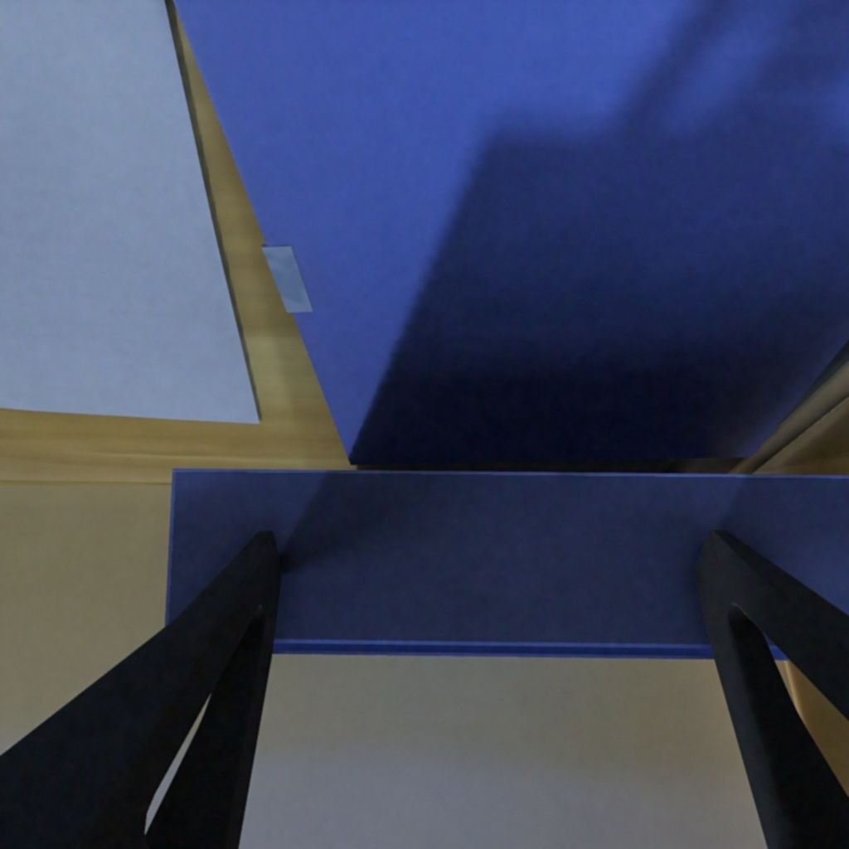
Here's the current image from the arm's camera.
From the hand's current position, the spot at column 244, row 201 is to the left.
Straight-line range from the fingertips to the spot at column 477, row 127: 12.5 centimeters.
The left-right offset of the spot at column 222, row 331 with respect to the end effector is 11.2 centimeters to the left.
